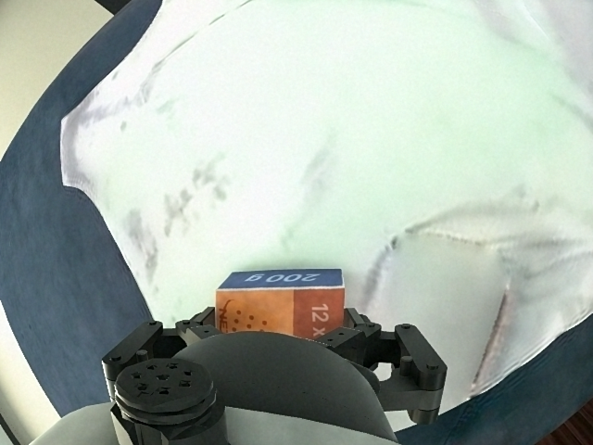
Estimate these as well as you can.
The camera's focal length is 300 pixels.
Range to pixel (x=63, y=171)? 10.2 inches
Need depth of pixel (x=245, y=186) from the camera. 8.9 inches
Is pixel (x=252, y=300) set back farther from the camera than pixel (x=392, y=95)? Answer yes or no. No
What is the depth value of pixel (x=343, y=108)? 8.3 inches
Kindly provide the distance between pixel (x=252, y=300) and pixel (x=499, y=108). 9.5 inches
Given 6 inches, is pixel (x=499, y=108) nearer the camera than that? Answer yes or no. No
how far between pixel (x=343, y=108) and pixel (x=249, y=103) 2.9 inches
